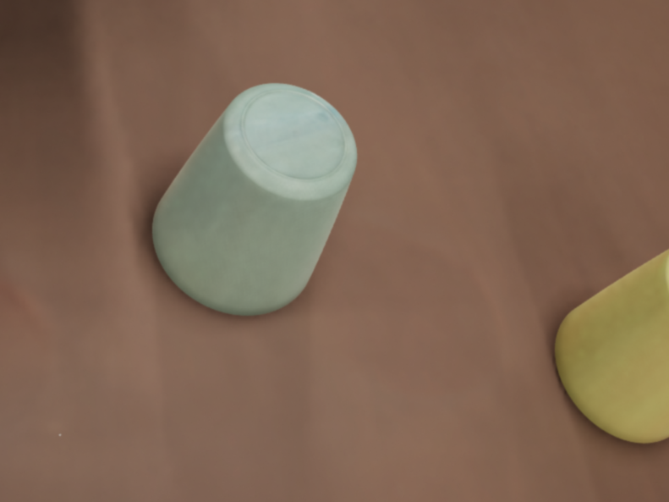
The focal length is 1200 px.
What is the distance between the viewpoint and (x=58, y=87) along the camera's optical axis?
556 mm

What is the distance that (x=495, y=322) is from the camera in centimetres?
57.7

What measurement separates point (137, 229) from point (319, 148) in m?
0.100

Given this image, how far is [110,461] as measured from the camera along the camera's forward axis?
0.472m

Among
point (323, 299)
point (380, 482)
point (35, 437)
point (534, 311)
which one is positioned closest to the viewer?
point (35, 437)

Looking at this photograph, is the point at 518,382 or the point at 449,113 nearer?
the point at 518,382

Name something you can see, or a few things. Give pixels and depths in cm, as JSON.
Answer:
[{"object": "mint green cup", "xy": [265, 218], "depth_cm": 47.7}]

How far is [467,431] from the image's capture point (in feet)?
1.770

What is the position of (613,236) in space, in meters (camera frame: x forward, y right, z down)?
(0.636, 0.148, -0.008)

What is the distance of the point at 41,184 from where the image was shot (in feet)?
1.724

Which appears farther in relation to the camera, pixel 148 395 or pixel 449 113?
pixel 449 113

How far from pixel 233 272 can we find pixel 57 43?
0.154m

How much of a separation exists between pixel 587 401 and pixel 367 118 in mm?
180

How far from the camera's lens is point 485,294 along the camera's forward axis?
58.4cm

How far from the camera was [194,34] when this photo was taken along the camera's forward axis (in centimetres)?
60.3

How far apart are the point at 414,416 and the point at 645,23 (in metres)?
0.337

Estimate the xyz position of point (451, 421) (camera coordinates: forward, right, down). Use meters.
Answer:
(0.539, 0.053, 0.077)

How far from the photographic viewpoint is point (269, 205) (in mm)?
471
